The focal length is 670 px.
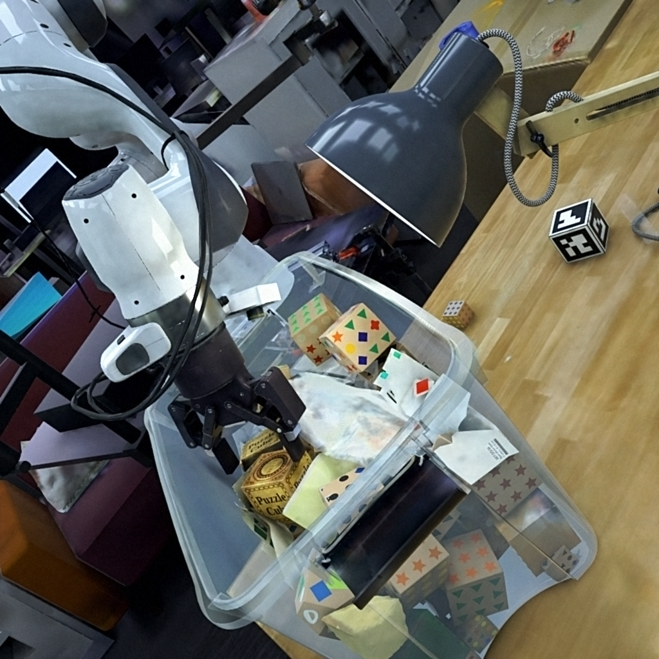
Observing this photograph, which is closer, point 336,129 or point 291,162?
point 336,129

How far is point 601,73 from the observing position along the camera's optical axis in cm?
125.8

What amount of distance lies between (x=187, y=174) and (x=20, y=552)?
1.723m

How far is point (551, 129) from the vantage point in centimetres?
59.5

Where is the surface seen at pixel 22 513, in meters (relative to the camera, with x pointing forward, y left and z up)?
(2.290, 1.048, -0.630)

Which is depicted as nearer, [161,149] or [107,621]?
[161,149]

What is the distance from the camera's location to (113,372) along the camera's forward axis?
0.633 m

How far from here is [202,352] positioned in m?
0.656

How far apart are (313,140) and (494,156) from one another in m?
1.392

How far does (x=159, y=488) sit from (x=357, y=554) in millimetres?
1806

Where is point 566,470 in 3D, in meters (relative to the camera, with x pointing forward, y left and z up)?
(0.733, -0.259, -0.154)

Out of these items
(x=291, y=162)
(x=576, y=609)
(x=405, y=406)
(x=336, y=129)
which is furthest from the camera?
(x=291, y=162)

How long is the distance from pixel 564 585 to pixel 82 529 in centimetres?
185.3

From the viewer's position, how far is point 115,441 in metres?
1.532

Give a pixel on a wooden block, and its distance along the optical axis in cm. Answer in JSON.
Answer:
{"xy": [372, 336], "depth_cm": 74.7}

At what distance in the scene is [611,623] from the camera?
1.959 ft

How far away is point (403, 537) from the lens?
20.49 inches

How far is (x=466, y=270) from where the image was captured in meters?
1.119
